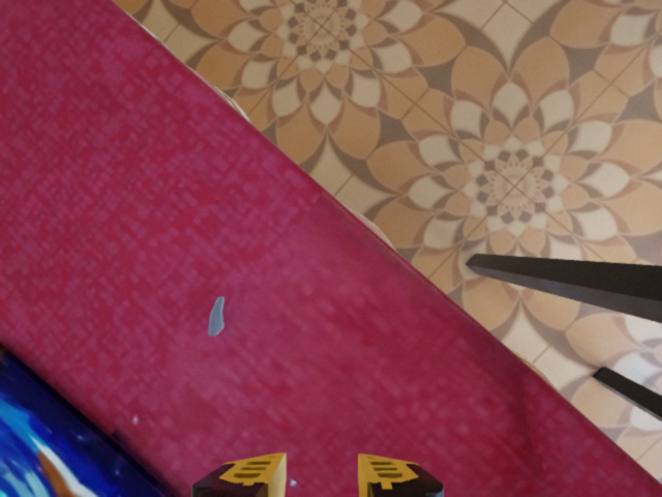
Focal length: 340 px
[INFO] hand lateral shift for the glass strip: Left by 0.073 m.
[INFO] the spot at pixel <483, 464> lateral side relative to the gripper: Right.
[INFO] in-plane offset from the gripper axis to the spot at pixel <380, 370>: Right by 0.038 m; up by 0.034 m.
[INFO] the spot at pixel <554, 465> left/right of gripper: Right.
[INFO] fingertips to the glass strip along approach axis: 0.059 m.
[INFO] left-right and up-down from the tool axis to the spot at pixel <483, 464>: Right by 0.104 m; down by 0.025 m.
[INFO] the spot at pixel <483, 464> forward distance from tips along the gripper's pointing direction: 0.046 m.
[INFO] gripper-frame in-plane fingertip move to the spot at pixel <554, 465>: Right by 0.148 m; down by 0.023 m.
